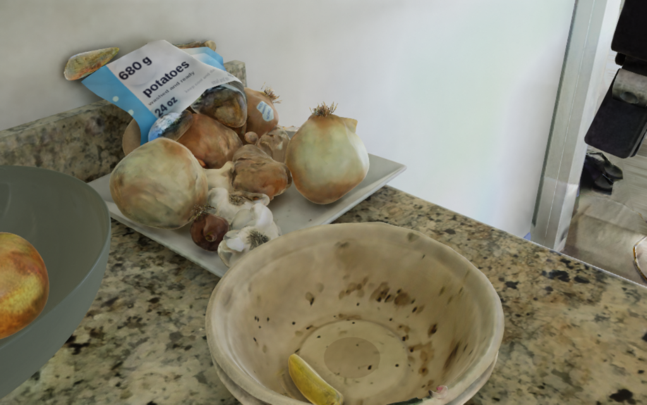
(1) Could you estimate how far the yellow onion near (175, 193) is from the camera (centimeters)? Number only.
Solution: 54.6
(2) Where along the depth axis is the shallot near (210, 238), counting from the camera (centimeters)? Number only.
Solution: 52.1
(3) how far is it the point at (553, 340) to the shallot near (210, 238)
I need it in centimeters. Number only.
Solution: 30.4
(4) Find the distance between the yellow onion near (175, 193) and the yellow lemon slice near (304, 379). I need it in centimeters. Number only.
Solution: 23.3
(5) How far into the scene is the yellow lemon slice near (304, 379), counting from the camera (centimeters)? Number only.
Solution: 40.2
